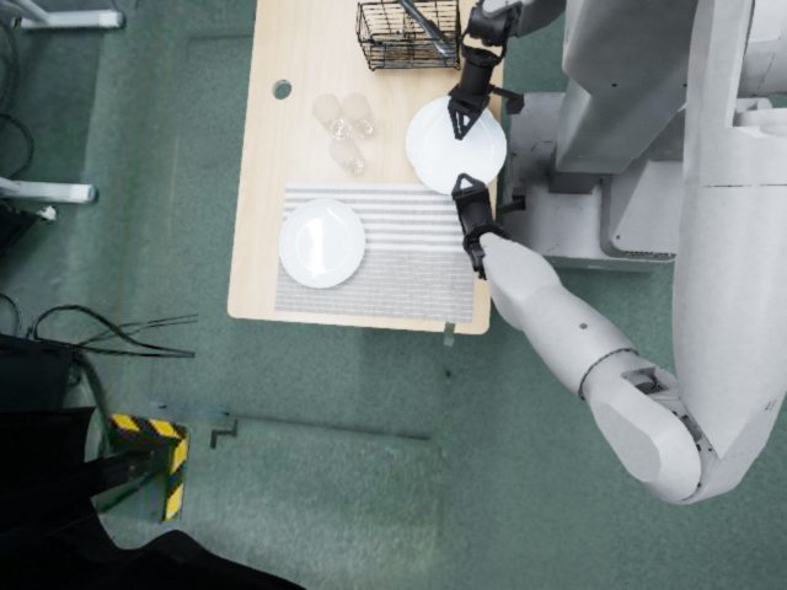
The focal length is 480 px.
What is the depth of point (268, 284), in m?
1.11
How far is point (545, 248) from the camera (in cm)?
141.1
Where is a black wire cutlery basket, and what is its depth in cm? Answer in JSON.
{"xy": [397, 64], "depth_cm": 108.8}
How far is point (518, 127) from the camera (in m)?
1.46
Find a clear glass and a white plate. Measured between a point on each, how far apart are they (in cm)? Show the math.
Clear glass: at (359, 122), depth ≈ 99.8 cm
White plate: at (320, 234), depth ≈ 108.7 cm
Difference in the image plane ≈ 24.1 cm
Depth difference = 108.7 - 99.8 = 8.9 cm
Straight-line distance = √(difference in the image plane² + depth difference²) = √(24.1² + 8.9²) = 25.7 cm
